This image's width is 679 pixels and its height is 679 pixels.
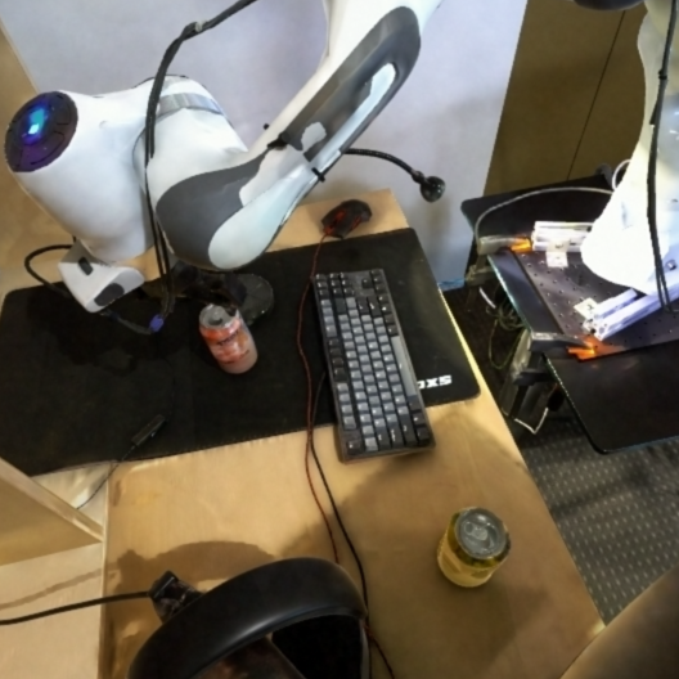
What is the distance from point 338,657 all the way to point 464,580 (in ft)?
0.743

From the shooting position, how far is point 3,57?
0.720 m

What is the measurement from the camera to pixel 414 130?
1.375 meters

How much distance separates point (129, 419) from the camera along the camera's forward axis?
0.776 metres

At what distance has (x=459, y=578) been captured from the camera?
0.587m

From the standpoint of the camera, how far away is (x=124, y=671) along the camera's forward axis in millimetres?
581

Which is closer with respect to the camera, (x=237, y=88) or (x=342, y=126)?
(x=342, y=126)

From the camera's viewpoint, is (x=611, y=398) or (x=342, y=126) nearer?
(x=342, y=126)

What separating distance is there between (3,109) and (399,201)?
1.055 m

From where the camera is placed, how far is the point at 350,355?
78.9cm

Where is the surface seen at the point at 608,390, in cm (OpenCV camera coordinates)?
(42.6, 8.0, 79.7)

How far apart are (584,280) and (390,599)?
65.3 cm

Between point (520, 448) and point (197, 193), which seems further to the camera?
point (520, 448)

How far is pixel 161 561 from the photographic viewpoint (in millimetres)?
654

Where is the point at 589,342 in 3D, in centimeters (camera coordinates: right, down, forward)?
(40.9, 0.5, 82.4)

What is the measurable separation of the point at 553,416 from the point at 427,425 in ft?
3.366

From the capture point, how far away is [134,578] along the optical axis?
25.35 inches
